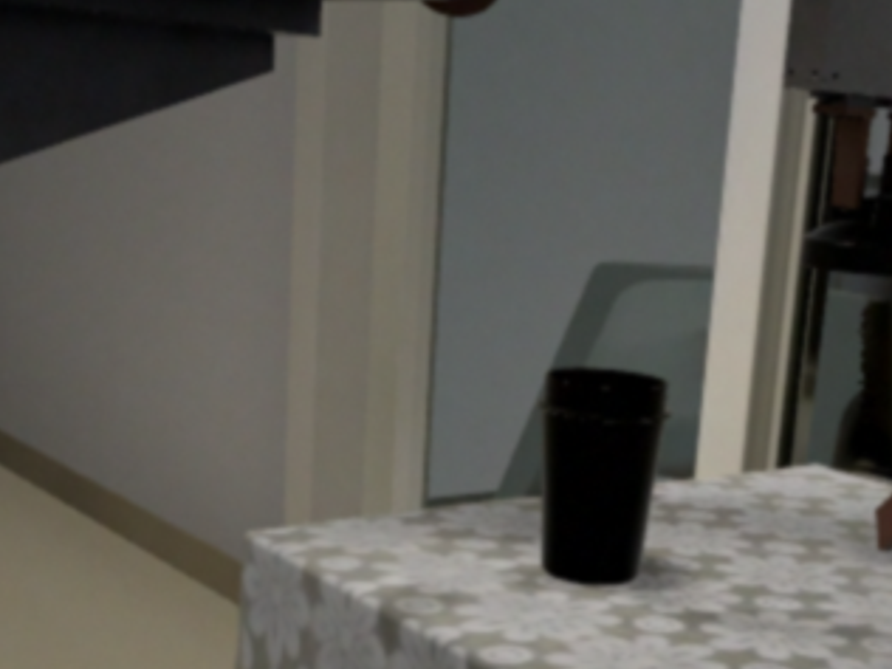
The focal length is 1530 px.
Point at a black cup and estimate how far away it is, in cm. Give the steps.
Pixel: (594, 506)
Edges: (586, 584), (607, 369)
Apparent span = sqrt((607 - 586)**2 + (584 - 369)**2) = 216 px
Actual span ~ 15.1 cm
Depth = focal length * actual span / apparent span = 1530 * 15.1 / 216 = 107.0 cm
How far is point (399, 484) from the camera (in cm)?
238.6
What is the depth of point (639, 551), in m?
1.026
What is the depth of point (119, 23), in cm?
54.5
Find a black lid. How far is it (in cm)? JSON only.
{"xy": [879, 221], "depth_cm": 104.8}
